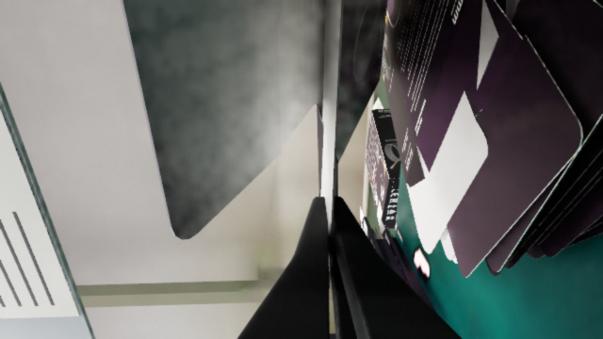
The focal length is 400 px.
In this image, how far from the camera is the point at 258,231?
1087 millimetres

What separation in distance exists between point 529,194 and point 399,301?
7.7 centimetres

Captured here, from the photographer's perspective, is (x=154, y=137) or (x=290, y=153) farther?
(x=290, y=153)

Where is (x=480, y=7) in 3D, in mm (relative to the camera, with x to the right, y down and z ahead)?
(66, -59, 147)

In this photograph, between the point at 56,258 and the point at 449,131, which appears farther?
the point at 56,258

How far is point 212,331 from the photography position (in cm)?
126.0

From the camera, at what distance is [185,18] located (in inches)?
2.46

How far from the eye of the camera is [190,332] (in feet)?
4.136

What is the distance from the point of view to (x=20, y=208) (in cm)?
42.9

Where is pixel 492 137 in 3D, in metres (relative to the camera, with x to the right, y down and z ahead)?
(0.070, -0.012, 0.148)

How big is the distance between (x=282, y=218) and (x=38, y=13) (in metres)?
0.711

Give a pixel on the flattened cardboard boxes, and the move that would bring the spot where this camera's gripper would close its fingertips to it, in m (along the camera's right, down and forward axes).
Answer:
[492,121], offset (0.062, -0.031, 0.023)

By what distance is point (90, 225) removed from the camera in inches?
42.09

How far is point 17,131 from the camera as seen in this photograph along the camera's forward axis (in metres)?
0.393

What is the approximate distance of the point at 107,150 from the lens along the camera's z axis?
0.970 m

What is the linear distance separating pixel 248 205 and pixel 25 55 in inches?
23.52

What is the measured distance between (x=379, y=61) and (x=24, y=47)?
89.8 centimetres

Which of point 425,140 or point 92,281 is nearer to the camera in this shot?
point 425,140
